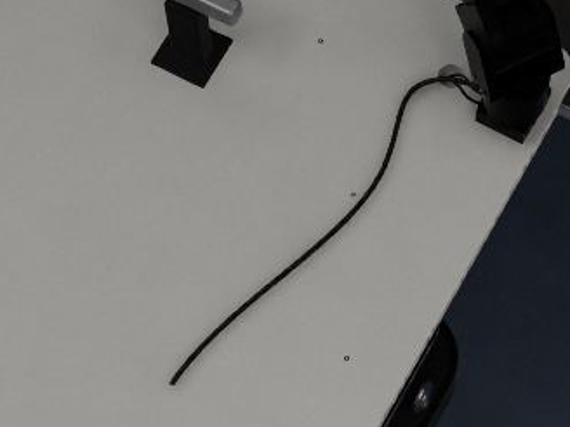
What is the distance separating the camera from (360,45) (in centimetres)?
249.7

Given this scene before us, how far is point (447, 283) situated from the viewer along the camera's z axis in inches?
94.15

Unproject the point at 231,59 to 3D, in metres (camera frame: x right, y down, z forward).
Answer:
(-0.052, -0.150, 2.496)

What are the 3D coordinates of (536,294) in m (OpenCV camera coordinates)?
(0.316, 0.102, 3.203)

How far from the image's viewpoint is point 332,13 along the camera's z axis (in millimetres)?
2513

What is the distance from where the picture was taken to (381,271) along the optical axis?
2399mm

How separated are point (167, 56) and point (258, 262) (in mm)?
235

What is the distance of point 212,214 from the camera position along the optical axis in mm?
2429

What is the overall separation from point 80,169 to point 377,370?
35.2 cm

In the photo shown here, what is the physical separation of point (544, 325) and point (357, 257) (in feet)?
2.713

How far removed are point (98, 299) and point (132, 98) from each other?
21.3 cm

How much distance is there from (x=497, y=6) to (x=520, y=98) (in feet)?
0.335

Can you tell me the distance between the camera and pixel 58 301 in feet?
7.870

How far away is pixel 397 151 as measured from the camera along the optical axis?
96.41 inches

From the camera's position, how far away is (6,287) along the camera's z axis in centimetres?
240.7

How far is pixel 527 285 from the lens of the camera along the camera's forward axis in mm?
3208

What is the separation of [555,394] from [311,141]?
81.1cm

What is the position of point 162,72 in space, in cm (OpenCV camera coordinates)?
(-11.9, -13.8, 249.3)
